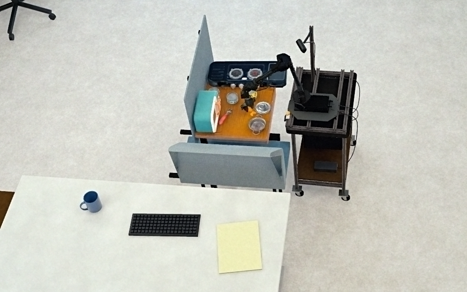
1. Report the longest visible dimension of the black keyboard at (141, 221).
About 0.36 m, I think.
2. I'm about to grab the blue mug at (89, 196). How wide is it?
0.11 m, roughly.
3. Could you estimate how far the blue mug at (89, 196) is from the camera?
It's about 3.91 m away.
